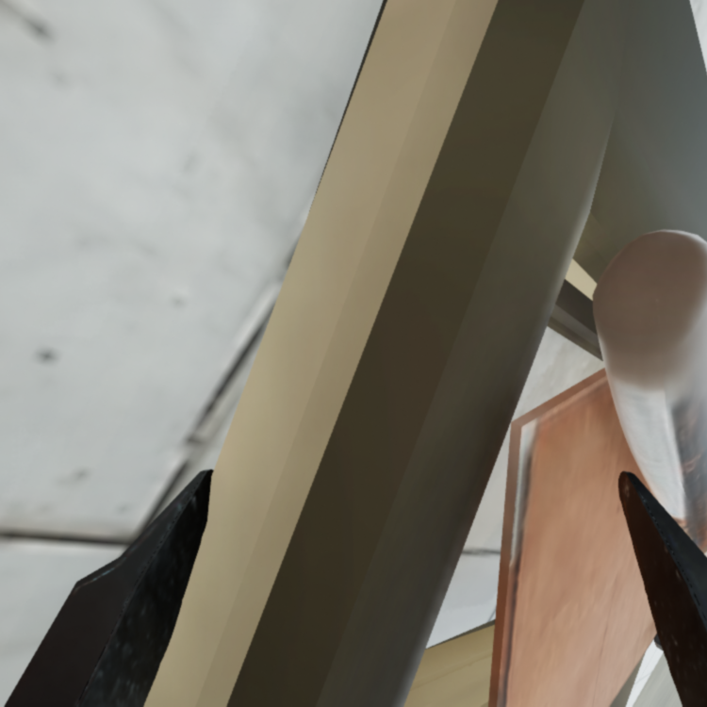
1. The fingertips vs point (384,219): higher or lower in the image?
lower
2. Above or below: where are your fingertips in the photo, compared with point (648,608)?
above
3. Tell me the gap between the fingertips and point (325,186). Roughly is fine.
7 centimeters
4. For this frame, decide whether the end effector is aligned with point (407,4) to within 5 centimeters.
no
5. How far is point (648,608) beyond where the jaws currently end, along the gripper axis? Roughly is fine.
4 centimeters
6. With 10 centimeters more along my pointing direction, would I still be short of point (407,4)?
no
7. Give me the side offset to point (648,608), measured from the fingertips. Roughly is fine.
right 12 centimeters
